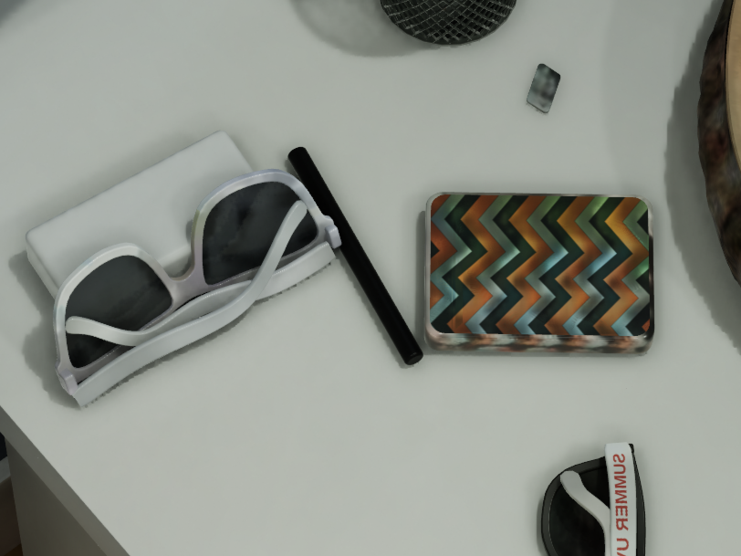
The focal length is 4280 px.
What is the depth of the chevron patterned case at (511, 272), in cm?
199.1
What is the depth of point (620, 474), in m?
1.939
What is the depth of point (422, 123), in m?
2.054
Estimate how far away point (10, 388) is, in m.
1.994
